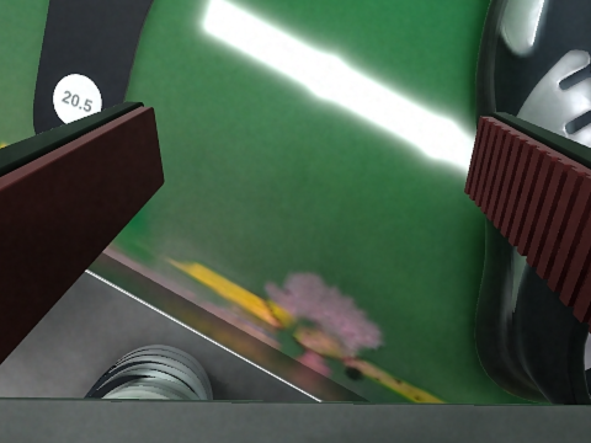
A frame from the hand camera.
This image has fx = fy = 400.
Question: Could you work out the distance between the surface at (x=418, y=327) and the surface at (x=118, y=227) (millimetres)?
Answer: 191 millimetres

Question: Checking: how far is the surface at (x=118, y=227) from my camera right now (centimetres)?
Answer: 8.8 centimetres

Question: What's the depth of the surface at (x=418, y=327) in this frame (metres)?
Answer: 0.232 metres

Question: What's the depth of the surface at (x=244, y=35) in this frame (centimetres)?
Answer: 22.0 centimetres

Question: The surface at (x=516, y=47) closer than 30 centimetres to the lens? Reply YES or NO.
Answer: YES

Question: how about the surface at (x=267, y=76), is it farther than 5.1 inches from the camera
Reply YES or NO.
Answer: YES

